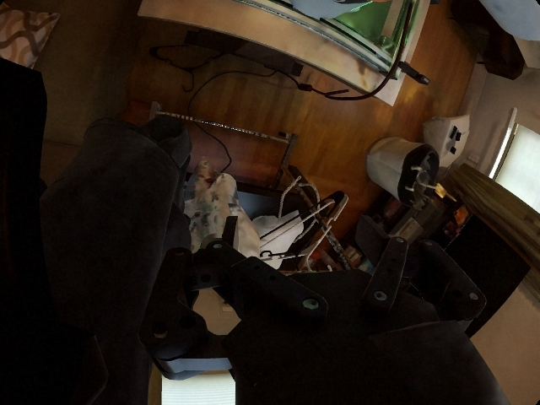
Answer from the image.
1. The distance from the gripper fingertips to point column 321, row 29 is what?
Approximately 39.3 centimeters
2. What 3D move, in the hand's own frame, puts the fingertips on point column 294, row 51?
4.4 centimeters right / 20.9 centimeters up / 31.8 centimeters forward
3. How far off is point column 327, row 41 from the hand's fingertips?
Approximately 42.3 centimeters
